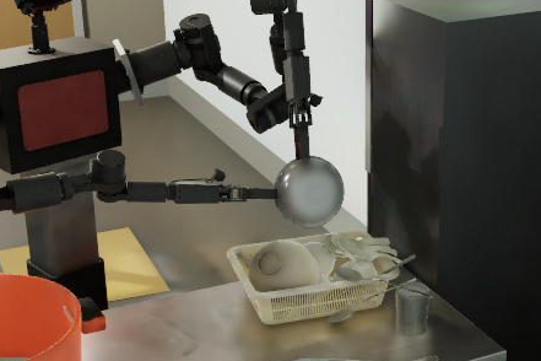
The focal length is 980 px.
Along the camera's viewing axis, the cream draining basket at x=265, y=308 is 2.3 meters out.
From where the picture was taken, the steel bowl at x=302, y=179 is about 2.2 meters away.
